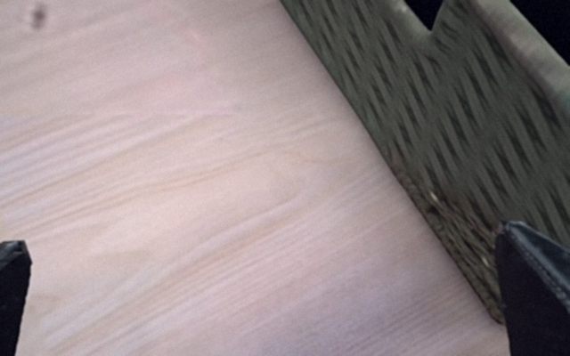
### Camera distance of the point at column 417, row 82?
243 mm.

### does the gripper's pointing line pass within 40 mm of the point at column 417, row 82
No.

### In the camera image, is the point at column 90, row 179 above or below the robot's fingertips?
Above.

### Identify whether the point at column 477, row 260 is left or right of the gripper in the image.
Right.

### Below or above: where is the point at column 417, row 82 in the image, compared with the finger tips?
Above.

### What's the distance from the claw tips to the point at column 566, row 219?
117 mm.

